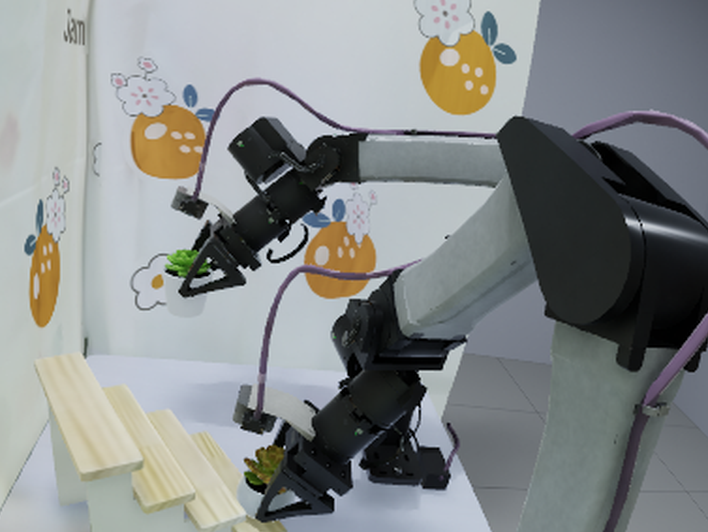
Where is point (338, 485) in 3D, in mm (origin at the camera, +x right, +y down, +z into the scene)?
(-11, 201, 485)

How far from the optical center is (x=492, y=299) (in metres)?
0.38

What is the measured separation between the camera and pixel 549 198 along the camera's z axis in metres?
0.27

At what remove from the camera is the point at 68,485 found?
0.52m

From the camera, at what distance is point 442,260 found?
40.1cm

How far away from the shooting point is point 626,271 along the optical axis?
0.709ft

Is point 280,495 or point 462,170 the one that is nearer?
point 280,495

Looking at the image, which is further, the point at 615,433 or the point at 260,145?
the point at 260,145

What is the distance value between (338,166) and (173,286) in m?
0.25

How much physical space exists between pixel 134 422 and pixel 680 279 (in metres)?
0.48

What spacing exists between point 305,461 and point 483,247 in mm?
256

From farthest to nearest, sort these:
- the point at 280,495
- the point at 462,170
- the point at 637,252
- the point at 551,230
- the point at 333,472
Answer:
the point at 462,170 → the point at 280,495 → the point at 333,472 → the point at 551,230 → the point at 637,252

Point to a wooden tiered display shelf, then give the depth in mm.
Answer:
(109,440), 393 mm

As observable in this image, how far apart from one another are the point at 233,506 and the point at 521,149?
1.310 ft

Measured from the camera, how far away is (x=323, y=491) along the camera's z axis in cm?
48.5

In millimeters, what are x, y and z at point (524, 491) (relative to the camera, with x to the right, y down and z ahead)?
(679, 825, 1945)

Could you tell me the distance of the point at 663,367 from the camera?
24.1 centimetres

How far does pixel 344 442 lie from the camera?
498mm
